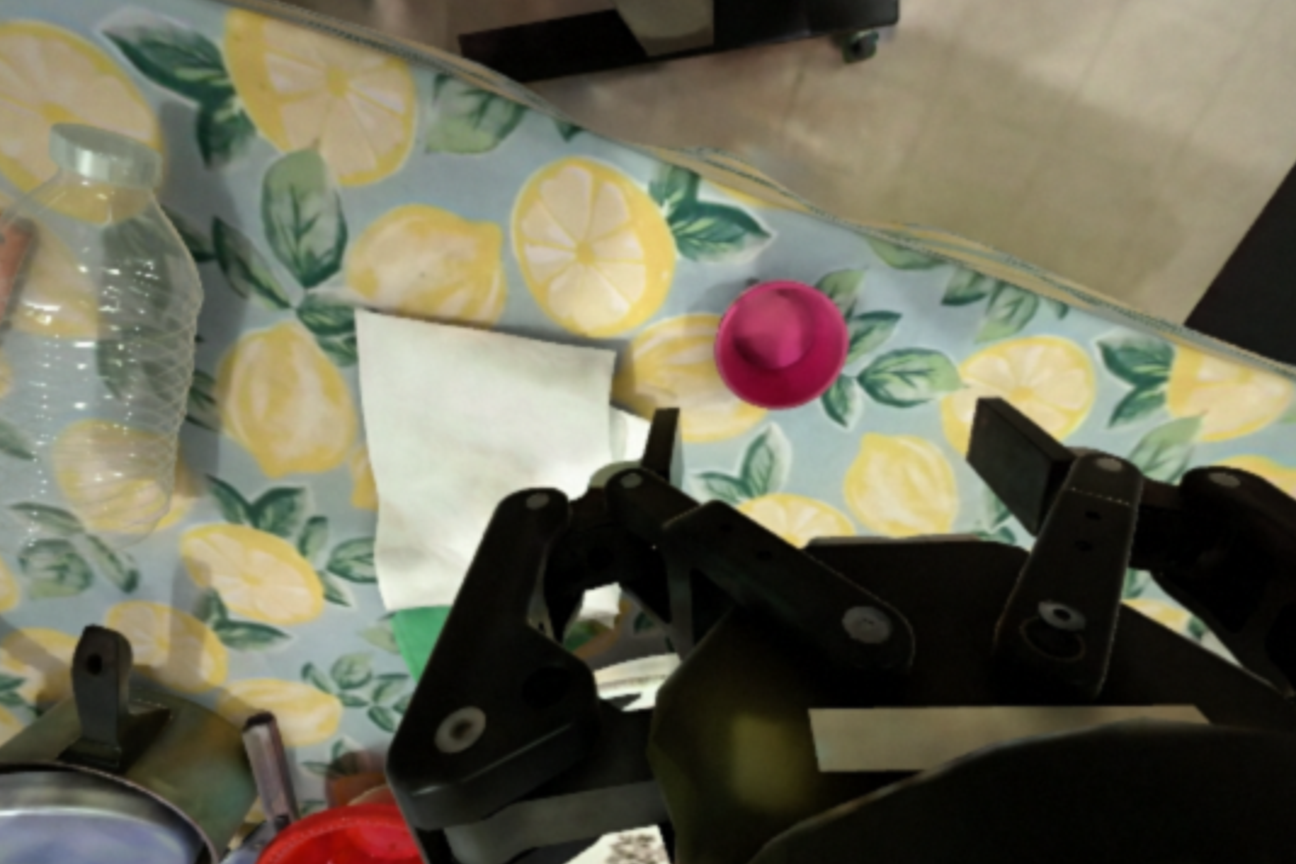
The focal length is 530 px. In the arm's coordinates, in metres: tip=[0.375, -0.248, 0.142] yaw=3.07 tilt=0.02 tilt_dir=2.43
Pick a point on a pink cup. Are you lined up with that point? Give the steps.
Pink cup: at (787, 326)
Where the gripper would land: (779, 328)
Offset right in the picture ≈ 0.004 m
Offset up in the picture ≈ 0.000 m
Picture right, in the arm's axes = (cos(yaw), sin(yaw)) = (cos(3.07), sin(3.07)) = (-0.997, 0.072)
Picture up, in the arm's axes = (-sin(yaw), cos(yaw)) = (-0.072, -0.997)
Move = offset right * picture right + offset up * picture up = 0.004 * (-0.997, 0.072) + 0.000 * (-0.072, -0.997) = (-0.004, 0.000) m
New position = tip + move = (0.375, -0.248) + (-0.004, 0.000) = (0.371, -0.248) m
Distance to move = sqrt((-0.004)^2 + 0.000^2) = 0.004 m
Lined up (within 0.02 m)? 0.004 < 0.02, so yes
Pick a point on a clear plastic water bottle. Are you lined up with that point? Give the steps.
Clear plastic water bottle: at (86, 462)
Where the gripper would land: (779, 328)
Offset right in the picture ≈ -0.305 m
Offset up in the picture ≈ -0.034 m
Picture right, in the arm's axes = (cos(yaw), sin(yaw)) = (cos(3.07), sin(3.07)) = (-0.997, 0.072)
Picture up, in the arm's axes = (-sin(yaw), cos(yaw)) = (-0.072, -0.997)
Move = offset right * picture right + offset up * picture up = -0.305 * (-0.997, 0.072) + (-0.034) * (-0.072, -0.997) = (0.307, 0.012) m
New position = tip + move = (0.375, -0.248) + (0.307, 0.012) = (0.682, -0.236) m
Distance to move = sqrt(0.307^2 + 0.012^2) = 0.307 m
Lined up (within 0.02 m)? 0.307 >= 0.02, so no
